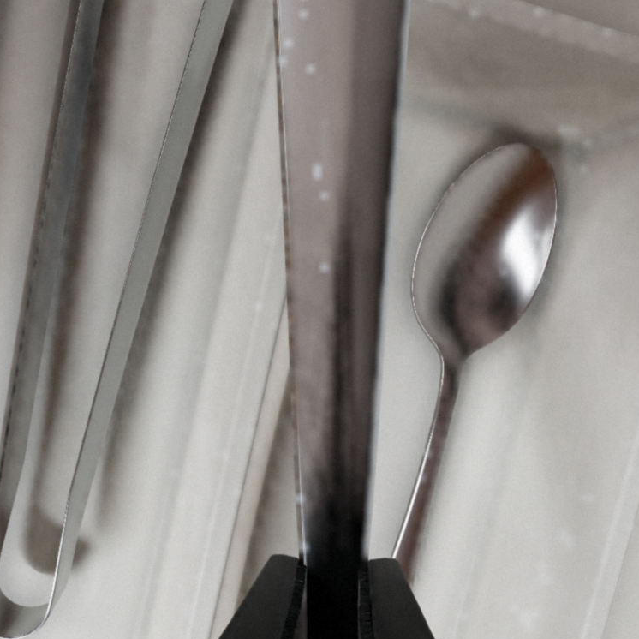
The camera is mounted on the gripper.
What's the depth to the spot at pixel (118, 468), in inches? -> 7.9 inches
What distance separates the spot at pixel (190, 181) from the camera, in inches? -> 7.7 inches
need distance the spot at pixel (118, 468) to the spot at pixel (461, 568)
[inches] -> 4.5 inches
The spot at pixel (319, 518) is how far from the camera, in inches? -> 3.4 inches
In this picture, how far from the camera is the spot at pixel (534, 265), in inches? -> 7.8 inches
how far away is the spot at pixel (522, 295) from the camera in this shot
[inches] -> 7.9 inches
